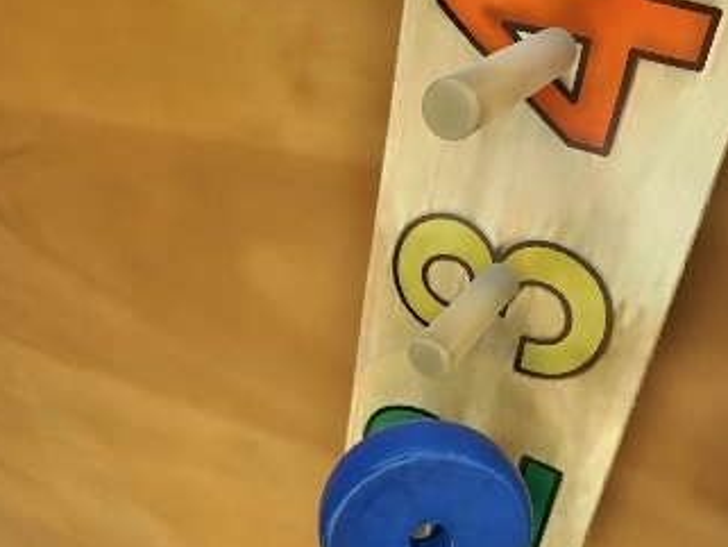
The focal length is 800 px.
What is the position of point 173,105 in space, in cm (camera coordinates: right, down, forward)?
(-4.2, -3.7, 17.7)

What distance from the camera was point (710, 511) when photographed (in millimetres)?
148

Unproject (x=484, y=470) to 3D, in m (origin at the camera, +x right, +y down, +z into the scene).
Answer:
(0.020, 0.033, 0.135)

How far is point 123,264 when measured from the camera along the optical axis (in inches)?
8.20

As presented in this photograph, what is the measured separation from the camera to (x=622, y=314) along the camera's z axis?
0.423 feet

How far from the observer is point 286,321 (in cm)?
18.6

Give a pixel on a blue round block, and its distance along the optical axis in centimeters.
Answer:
(484, 523), 13.9 centimeters

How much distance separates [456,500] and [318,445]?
2.64 inches

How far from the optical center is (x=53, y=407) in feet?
0.838

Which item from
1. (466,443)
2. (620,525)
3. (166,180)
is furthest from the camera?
(166,180)

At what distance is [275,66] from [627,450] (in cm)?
10.2

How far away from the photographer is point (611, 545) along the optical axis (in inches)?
6.45

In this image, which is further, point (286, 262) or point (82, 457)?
point (82, 457)

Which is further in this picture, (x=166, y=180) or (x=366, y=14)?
(x=166, y=180)

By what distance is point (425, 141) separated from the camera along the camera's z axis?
5.31 inches

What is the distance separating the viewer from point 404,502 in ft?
0.447

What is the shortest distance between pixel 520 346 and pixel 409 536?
38mm
